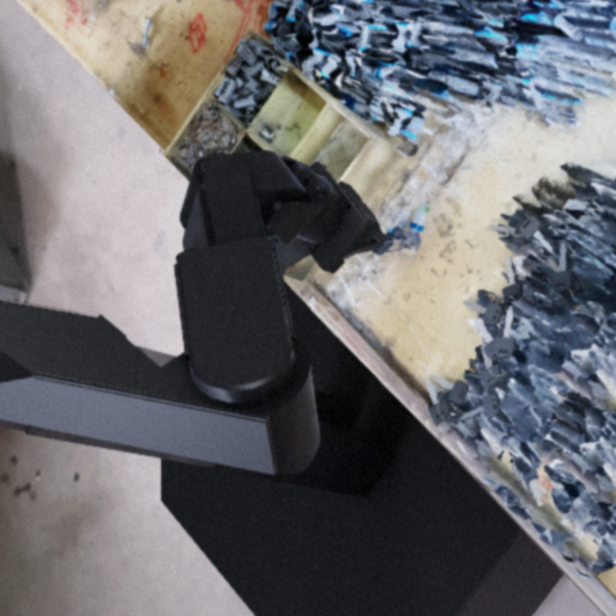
> Range to the point at x=603, y=90 in m?
1.45 m
> Checking: how far is the point at x=539, y=187 from my camera right now in m?
1.45 m
> In this picture, how far from the camera is the point at x=590, y=339 in m?
1.38 m
> Find the distance between the point at x=362, y=615 and the camera. (Unit: m)
2.19 m
> From the camera, how far is the point at x=209, y=169 in m?
1.34 m
> What depth does the camera see the point at x=332, y=615 at in m?
2.23 m
> For this image, is the point at x=519, y=611 less than 1 m away from the camera?
no
